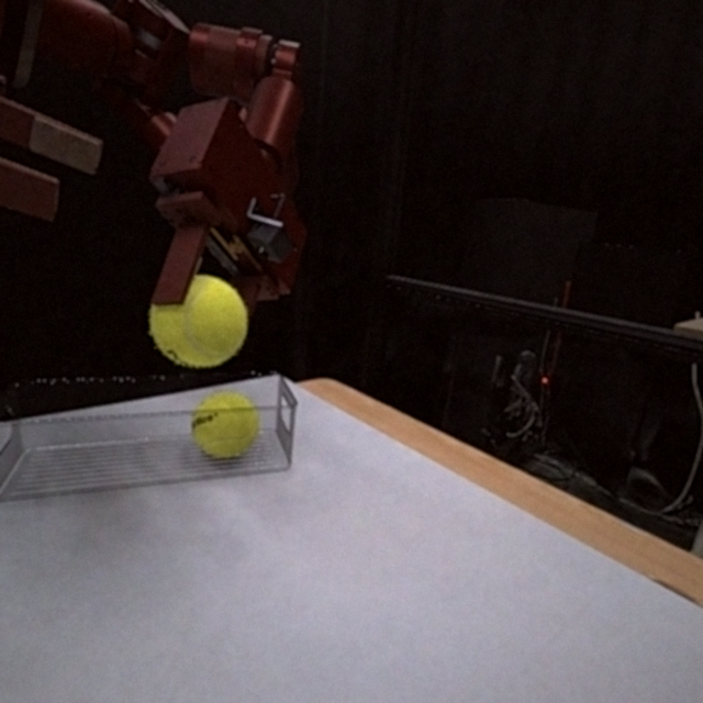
width (the yellow tennis ball seen at (222, 334)) ... 0.065 m.
